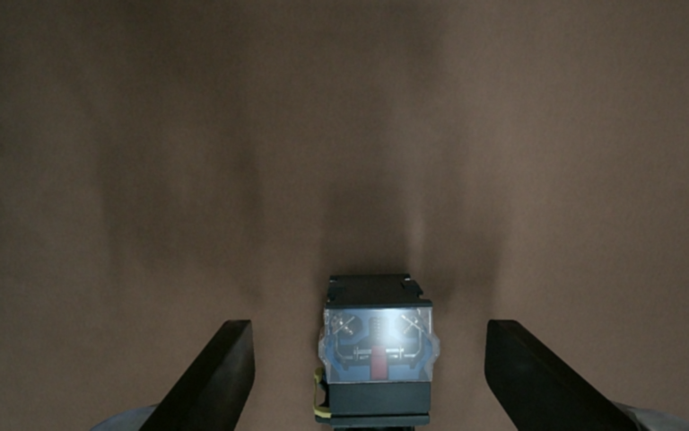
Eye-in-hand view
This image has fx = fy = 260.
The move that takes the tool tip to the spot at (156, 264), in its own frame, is 85 mm left, 17 mm up and 21 mm forward.
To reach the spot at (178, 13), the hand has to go left.
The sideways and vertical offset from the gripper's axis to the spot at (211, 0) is 55 mm left and 113 mm up.
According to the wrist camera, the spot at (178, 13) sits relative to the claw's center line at 108 mm up.
